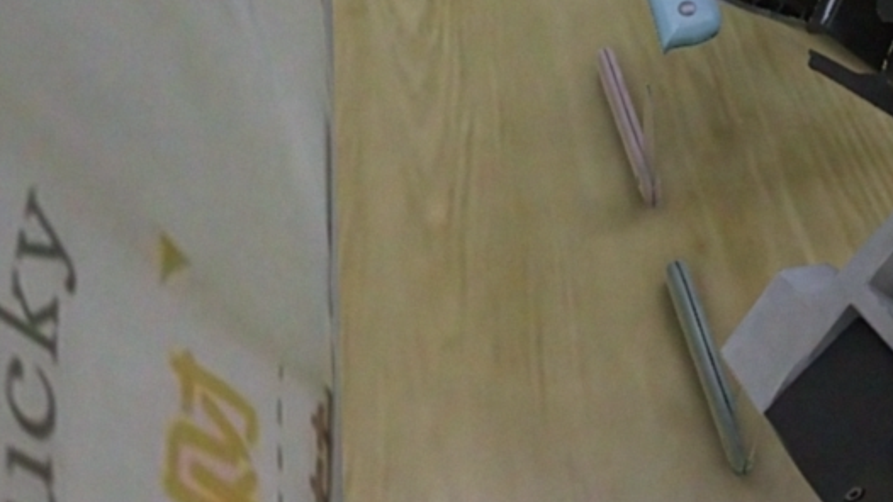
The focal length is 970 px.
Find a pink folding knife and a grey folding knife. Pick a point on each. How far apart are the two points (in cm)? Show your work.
Pink folding knife: pixel (645, 150), depth ≈ 44.0 cm
Grey folding knife: pixel (741, 411), depth ≈ 35.8 cm
Gap in the image plane ≈ 9.9 cm
Depth gap = 44.0 − 35.8 = 8.2 cm
Distance = √(gap in the image plane² + depth gap²) = √(9.9² + 8.2²) = 12.9 cm
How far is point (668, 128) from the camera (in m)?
0.49
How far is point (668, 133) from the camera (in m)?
0.49
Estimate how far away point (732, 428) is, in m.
0.37
